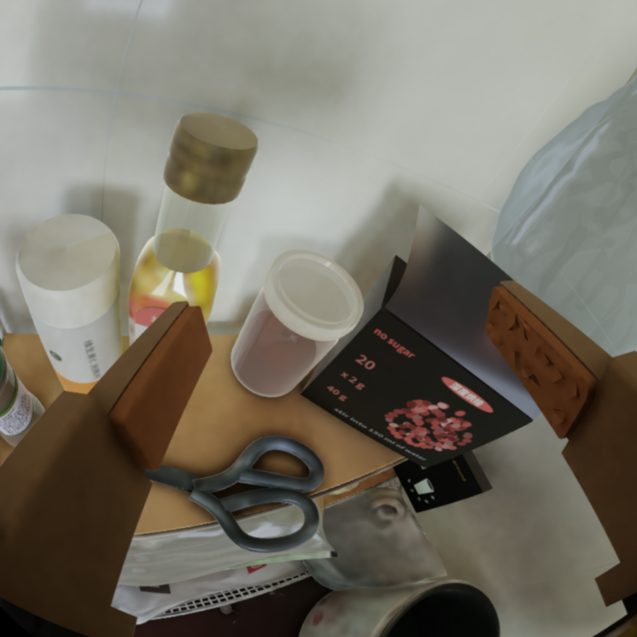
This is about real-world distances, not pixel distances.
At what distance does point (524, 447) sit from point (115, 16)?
528mm

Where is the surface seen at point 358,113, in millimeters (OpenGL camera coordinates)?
(23, 121, -160)

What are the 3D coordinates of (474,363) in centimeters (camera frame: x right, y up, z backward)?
(10.1, -3.2, -19.1)

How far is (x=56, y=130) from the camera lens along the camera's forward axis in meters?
0.10

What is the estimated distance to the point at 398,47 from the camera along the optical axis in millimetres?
126

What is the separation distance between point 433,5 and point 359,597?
0.65 meters

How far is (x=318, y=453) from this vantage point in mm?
250

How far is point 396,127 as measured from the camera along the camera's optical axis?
0.17 m

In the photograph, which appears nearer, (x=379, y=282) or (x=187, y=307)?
(x=187, y=307)

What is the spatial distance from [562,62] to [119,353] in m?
0.39

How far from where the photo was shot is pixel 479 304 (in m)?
0.19

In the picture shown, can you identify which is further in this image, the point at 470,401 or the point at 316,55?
the point at 470,401

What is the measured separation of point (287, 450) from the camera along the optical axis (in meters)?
0.23

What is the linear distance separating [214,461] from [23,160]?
0.23 m

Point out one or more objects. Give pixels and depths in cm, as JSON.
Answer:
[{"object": "dark grey scissors", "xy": [285, 492], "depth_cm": 20.7}]

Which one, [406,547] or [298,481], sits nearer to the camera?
[298,481]

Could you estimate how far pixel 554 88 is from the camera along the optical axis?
0.546ft

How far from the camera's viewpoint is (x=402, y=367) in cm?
21.3
